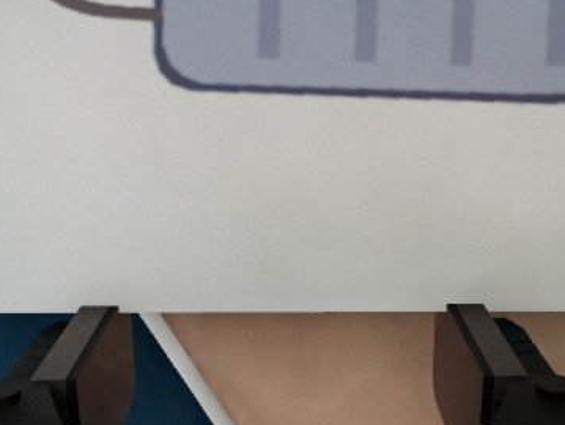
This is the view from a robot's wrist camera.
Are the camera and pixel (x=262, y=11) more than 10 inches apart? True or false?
False.

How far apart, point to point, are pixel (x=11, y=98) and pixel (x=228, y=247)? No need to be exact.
The vector from pixel (x=11, y=98) to pixel (x=228, y=247) has a length of 2 inches.

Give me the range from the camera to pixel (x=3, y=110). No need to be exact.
Judging by eye, pixel (x=3, y=110) is 6 inches from the camera.

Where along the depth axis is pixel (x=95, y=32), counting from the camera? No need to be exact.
Pixel (x=95, y=32) is at a depth of 6 inches.

